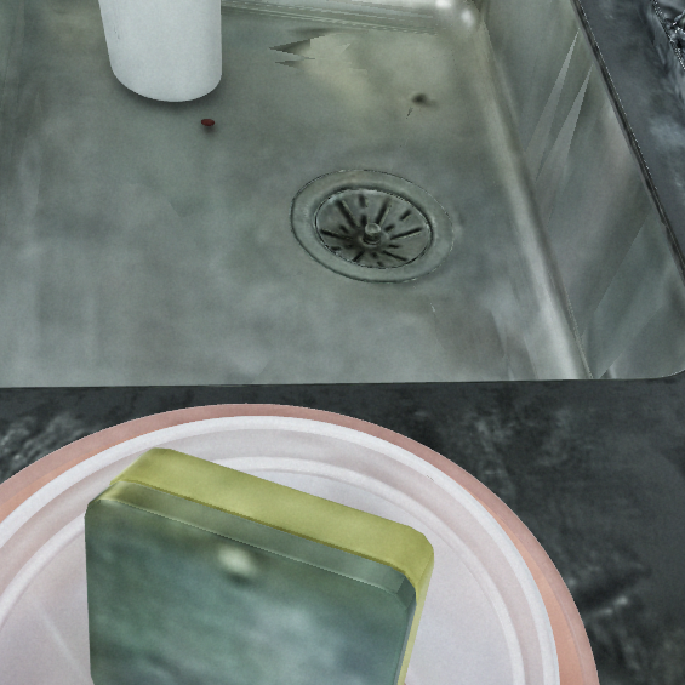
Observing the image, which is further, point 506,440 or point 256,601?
point 506,440

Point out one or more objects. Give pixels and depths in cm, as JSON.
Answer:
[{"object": "sink basket strainer", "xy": [352, 229], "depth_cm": 65.7}, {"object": "sponge", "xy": [207, 608], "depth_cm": 17.7}]

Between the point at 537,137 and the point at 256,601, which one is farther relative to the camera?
the point at 537,137

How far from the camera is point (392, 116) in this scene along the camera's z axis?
0.72m

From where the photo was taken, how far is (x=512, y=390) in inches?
14.00

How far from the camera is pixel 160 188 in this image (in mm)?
638

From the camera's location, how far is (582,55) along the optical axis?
558 mm

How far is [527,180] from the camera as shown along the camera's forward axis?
2.132 feet

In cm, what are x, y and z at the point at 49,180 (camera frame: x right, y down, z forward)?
(-18.0, -9.8, 62.9)

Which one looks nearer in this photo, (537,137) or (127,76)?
(537,137)

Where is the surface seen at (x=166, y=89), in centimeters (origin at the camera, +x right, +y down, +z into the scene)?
(-11.6, -17.3, 68.6)

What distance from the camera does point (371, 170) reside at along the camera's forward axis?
682mm

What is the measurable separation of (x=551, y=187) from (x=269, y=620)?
0.49m

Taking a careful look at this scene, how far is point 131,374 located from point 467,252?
0.24 m

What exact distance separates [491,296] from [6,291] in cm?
29.3

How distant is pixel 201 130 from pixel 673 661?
1.717 feet

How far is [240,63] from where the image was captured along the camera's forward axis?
0.74 metres

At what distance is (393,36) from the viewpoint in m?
0.79
